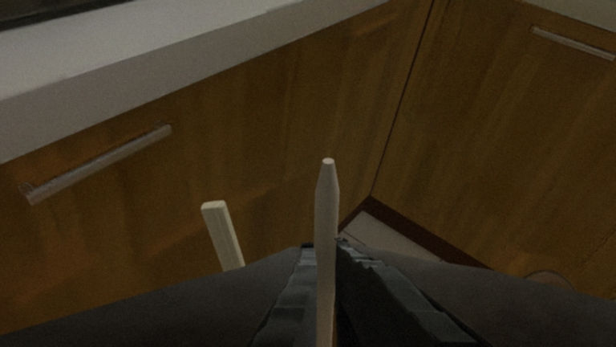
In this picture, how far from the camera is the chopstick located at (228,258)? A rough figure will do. 14cm
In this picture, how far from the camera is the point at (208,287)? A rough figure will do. 4cm
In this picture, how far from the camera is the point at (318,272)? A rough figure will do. 9cm
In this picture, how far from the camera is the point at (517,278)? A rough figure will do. 4cm
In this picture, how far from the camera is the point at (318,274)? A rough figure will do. 9cm
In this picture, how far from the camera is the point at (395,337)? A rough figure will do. 3cm
